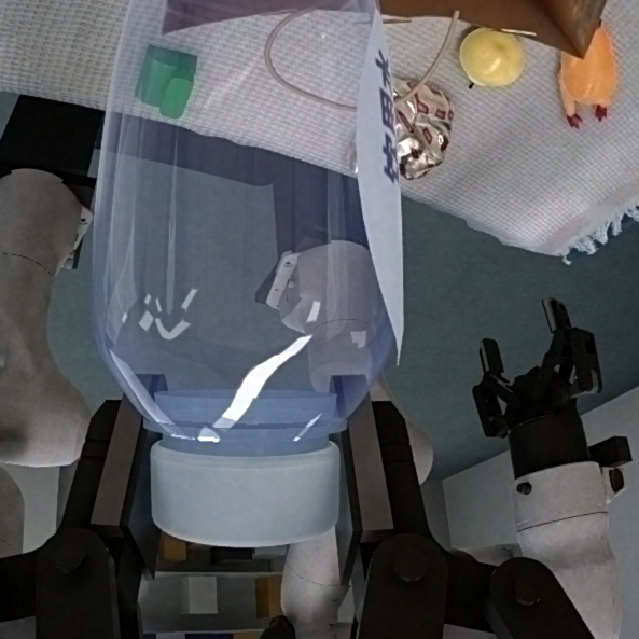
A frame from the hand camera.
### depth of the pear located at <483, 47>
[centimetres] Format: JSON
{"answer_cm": 54.8}

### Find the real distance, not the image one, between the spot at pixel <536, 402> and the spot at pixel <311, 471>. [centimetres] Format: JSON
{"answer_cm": 45.6}

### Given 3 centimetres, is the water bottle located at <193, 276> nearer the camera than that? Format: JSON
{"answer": false}

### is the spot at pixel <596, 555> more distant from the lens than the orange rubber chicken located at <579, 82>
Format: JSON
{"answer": false}

